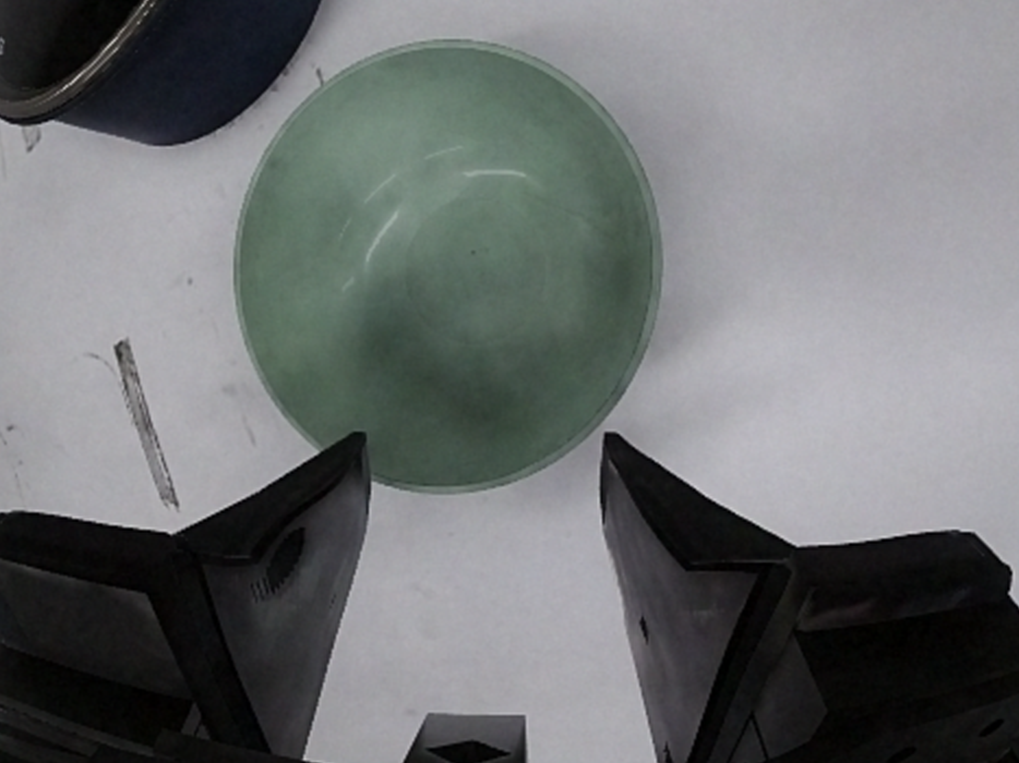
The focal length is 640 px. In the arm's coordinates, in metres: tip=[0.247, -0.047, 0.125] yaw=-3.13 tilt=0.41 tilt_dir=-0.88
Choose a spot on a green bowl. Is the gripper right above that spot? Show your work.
Green bowl: at (505, 323)
Going straight down, the gripper lands at: (551, 399)
Error right in the image ≈ -0.020 m
Error up in the image ≈ 0.024 m
Image right, in the arm's axes = (cos(yaw), sin(yaw)) = (cos(-3.13), sin(-3.13)) = (-1.000, -0.012)
Image up, in the arm's axes = (-sin(yaw), cos(yaw)) = (0.012, -1.000)
Move = error right * image right + error up * image up = -0.020 * (-1.000, -0.012) + 0.024 * (0.012, -1.000) = (0.020, -0.024) m
New position = tip + move = (0.247, -0.047) + (0.020, -0.024) = (0.267, -0.071) m
Length of the move = sqrt(0.020^2 + (-0.024)^2) = 0.031 m
Lined up (within 0.02 m)? 0.031 >= 0.02, so no
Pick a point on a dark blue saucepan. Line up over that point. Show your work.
Dark blue saucepan: at (241, 18)
Going straight down, the gripper lands at: (551, 399)
Error right in the image ≈ -0.113 m
Error up in the image ≈ 0.137 m
Image right, in the arm's axes = (cos(yaw), sin(yaw)) = (cos(-3.13), sin(-3.13)) = (-1.000, -0.012)
Image up, in the arm's axes = (-sin(yaw), cos(yaw)) = (0.012, -1.000)
Move = error right * image right + error up * image up = -0.113 * (-1.000, -0.012) + 0.137 * (0.012, -1.000) = (0.115, -0.136) m
New position = tip + move = (0.247, -0.047) + (0.115, -0.136) = (0.362, -0.183) m
Length of the move = sqrt(0.115^2 + (-0.136)^2) = 0.178 m
Already lined up (within 0.02 m)? 0.178 >= 0.02, so no
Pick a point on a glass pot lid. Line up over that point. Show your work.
Glass pot lid: at (51, 20)
Going straight down, the gripper lands at: (551, 399)
Error right in the image ≈ -0.164 m
Error up in the image ≈ 0.130 m
Image right, in the arm's axes = (cos(yaw), sin(yaw)) = (cos(-3.13), sin(-3.13)) = (-1.000, -0.012)
Image up, in the arm's axes = (-sin(yaw), cos(yaw)) = (0.012, -1.000)
Move = error right * image right + error up * image up = -0.164 * (-1.000, -0.012) + 0.130 * (0.012, -1.000) = (0.166, -0.128) m
New position = tip + move = (0.247, -0.047) + (0.166, -0.128) = (0.413, -0.175) m
Length of the move = sqrt(0.166^2 + (-0.128)^2) = 0.210 m
Already lined up (within 0.02 m)? 0.210 >= 0.02, so no
